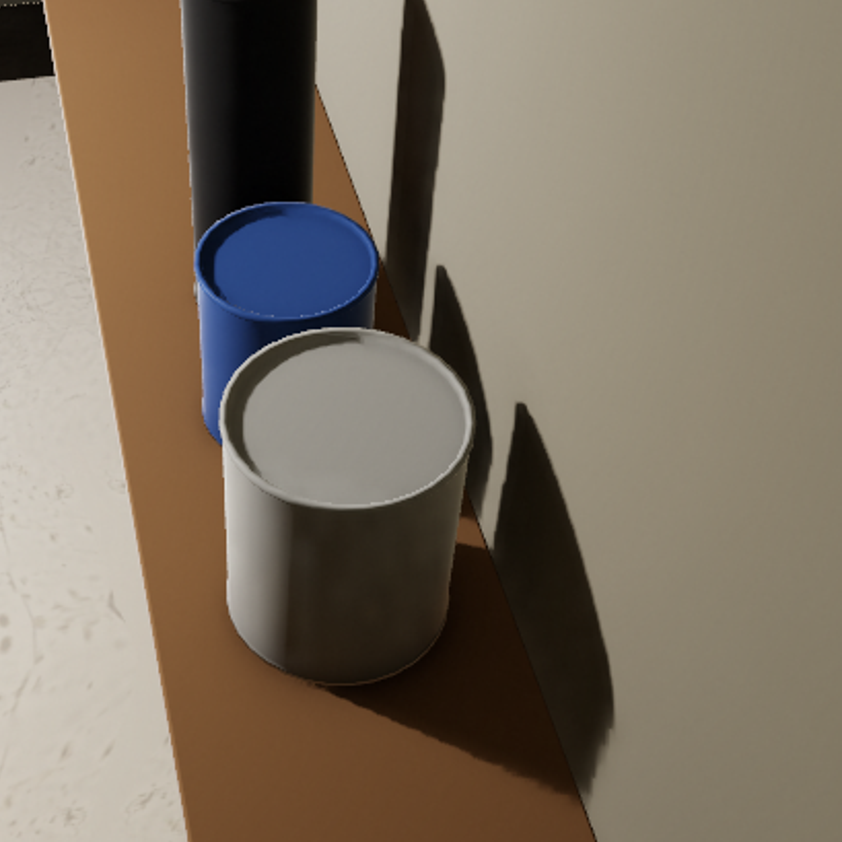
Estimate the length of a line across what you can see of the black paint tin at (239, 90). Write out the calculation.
Actual span ≈ 6.0 cm
Endpoints: (185, 94), (314, 86)
Span in the image = √((314 - 185)² + (94 - 86)²) = 129 px
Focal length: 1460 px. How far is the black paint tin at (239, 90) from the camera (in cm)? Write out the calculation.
Distance from the camera = focal length · actual span / span in the image = 1460 · 6.0 / 129 = 67.9 cm
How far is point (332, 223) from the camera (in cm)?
68.0
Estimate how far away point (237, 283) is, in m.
0.653
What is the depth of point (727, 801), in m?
0.446
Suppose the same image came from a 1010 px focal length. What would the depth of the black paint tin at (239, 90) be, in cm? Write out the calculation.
Distance from the camera = focal length · actual span / span in the image = 1010 · 6.0 / 129 = 47.0 cm
